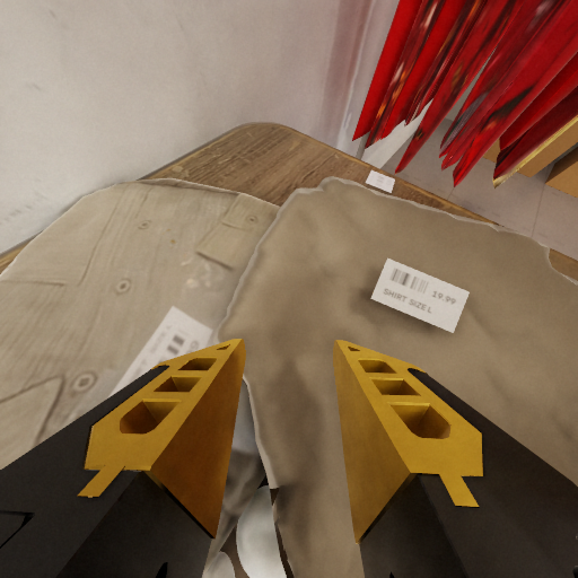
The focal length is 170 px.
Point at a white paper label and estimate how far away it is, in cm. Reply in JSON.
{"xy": [382, 183], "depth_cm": 25.4}
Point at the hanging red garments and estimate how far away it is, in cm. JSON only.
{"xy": [528, 38], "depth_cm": 24.1}
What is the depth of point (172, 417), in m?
0.041
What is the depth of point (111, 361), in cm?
12.4
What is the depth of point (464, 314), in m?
0.152
